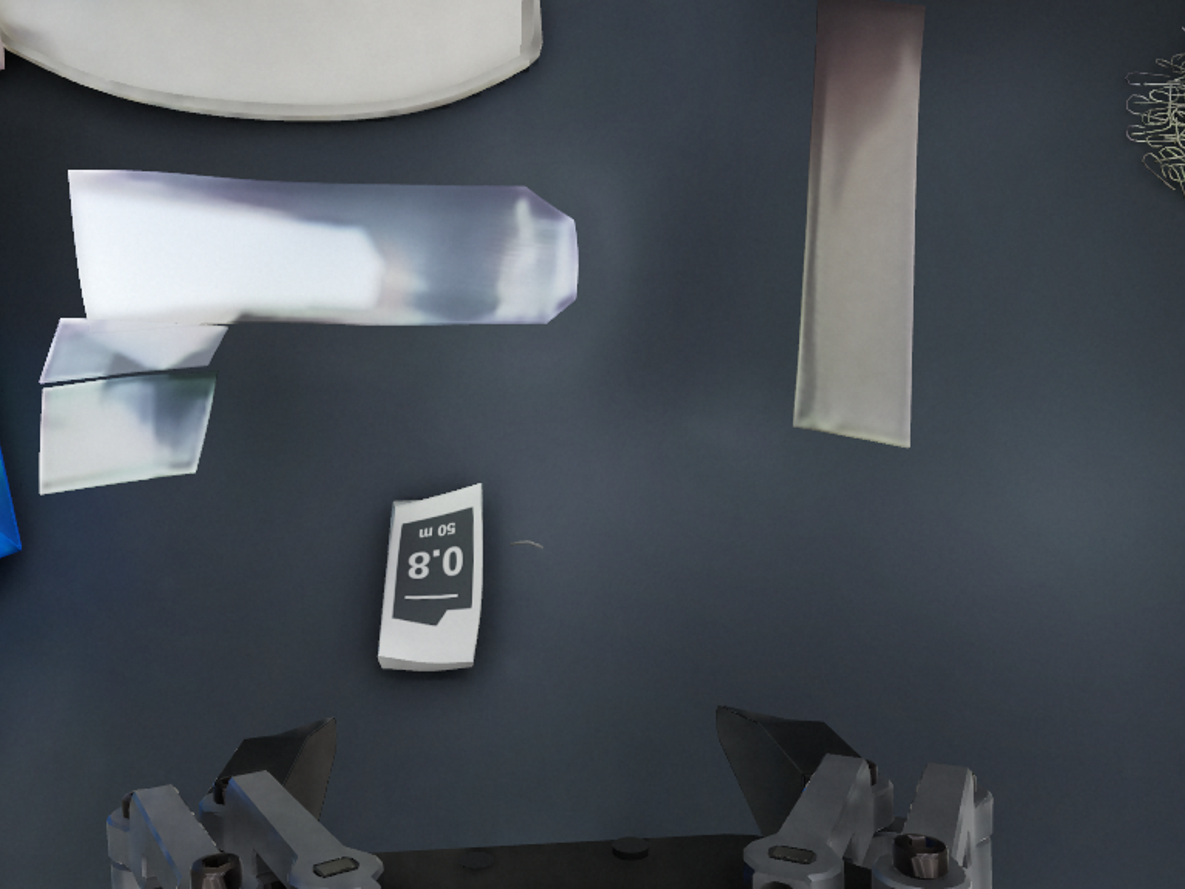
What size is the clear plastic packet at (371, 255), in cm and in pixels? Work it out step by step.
Actual size ~ 18.9 cm
Edge pixels: (75, 244), (578, 264)
Apparent size = sqrt((578 - 75)**2 + (264 - 244)**2) = 503 px
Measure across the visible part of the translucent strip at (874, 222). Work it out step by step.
Actual size ~ 3.9 cm
Edge pixels: (807, 220), (914, 224)
Apparent size = sqrt((914 - 807)**2 + (224 - 220)**2) = 107 px
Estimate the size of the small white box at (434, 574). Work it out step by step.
Actual size ~ 5.6 cm
Edge pixels: (425, 671), (442, 494)
Apparent size = sqrt((442 - 425)**2 + (671 - 494)**2) = 178 px
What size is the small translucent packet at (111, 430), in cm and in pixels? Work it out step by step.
Actual size ~ 5.8 cm
Edge pixels: (40, 441), (209, 417)
Apparent size = sqrt((209 - 40)**2 + (441 - 417)**2) = 171 px
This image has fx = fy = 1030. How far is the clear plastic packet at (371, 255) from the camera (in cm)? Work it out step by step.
Depth = focal length * actual size / apparent size = 1030 * 18.9 / 503 = 38.7 cm
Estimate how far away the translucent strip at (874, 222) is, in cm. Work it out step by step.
Depth = focal length * actual size / apparent size = 1030 * 3.9 / 107 = 37.5 cm
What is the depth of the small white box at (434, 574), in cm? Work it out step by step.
Depth = focal length * actual size / apparent size = 1030 * 5.6 / 178 = 32.4 cm
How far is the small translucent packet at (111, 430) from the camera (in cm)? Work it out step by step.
Depth = focal length * actual size / apparent size = 1030 * 5.8 / 171 = 34.9 cm
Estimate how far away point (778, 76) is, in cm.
41.5
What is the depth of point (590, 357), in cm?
36.2
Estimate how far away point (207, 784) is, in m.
0.304
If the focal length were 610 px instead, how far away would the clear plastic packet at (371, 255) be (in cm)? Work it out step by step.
Depth = focal length * actual size / apparent size = 610 * 18.9 / 503 = 22.9 cm
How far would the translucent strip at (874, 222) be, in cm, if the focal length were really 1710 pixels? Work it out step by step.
Depth = focal length * actual size / apparent size = 1710 * 3.9 / 107 = 62.3 cm
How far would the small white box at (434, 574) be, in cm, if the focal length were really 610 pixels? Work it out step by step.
Depth = focal length * actual size / apparent size = 610 * 5.6 / 178 = 19.2 cm
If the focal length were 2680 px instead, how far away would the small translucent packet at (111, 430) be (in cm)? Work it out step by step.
Depth = focal length * actual size / apparent size = 2680 * 5.8 / 171 = 90.9 cm
